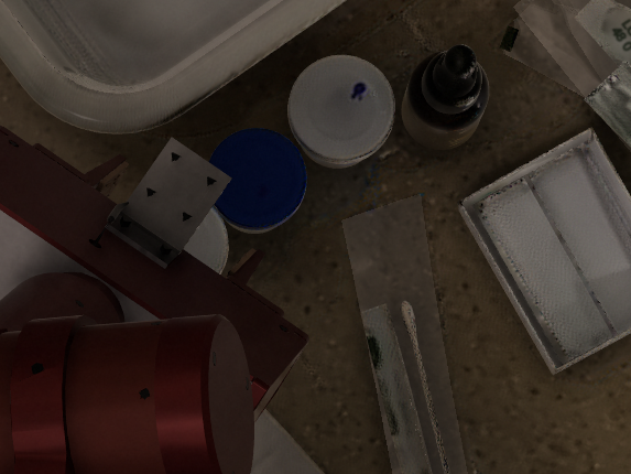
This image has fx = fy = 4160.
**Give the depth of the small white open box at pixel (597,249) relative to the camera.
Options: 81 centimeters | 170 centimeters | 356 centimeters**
170 centimeters

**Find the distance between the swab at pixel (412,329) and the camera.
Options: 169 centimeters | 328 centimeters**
169 centimeters

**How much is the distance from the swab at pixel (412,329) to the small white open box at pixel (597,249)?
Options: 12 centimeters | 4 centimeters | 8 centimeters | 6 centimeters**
8 centimeters

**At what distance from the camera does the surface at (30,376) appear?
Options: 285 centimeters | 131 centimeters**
131 centimeters

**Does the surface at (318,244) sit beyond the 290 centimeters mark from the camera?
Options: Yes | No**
No

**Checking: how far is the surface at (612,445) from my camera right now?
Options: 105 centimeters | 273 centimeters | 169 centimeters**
169 centimeters

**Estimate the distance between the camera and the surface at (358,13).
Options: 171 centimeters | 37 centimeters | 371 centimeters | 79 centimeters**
171 centimeters

